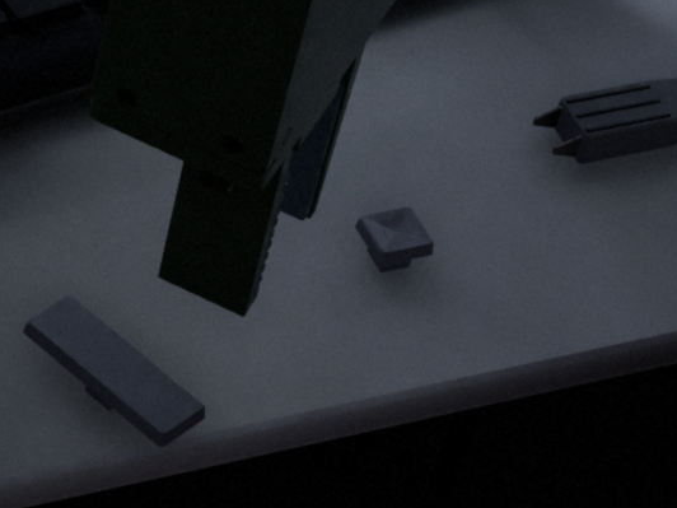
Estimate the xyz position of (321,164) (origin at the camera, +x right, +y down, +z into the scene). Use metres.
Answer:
(-0.004, -0.022, 0.846)

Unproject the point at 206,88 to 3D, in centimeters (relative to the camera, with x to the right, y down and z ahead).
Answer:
(-2.8, -3.5, 71.5)

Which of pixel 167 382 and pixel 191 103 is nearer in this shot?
pixel 191 103

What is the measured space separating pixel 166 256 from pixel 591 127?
0.545 ft

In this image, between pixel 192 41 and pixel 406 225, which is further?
pixel 406 225

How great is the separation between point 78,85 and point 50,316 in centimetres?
9.5

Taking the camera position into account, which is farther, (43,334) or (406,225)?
(406,225)

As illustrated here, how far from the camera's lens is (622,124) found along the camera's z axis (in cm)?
94.9

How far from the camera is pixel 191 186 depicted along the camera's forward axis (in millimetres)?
809

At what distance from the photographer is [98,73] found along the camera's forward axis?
72.5cm

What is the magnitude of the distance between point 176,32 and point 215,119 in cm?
2.2

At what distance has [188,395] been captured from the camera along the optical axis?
0.84 metres

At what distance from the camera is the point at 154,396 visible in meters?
0.84

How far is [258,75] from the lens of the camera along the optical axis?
27.82 inches

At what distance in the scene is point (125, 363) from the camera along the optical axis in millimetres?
848

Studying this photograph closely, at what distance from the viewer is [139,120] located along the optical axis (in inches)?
28.68

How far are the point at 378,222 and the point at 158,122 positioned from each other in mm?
184
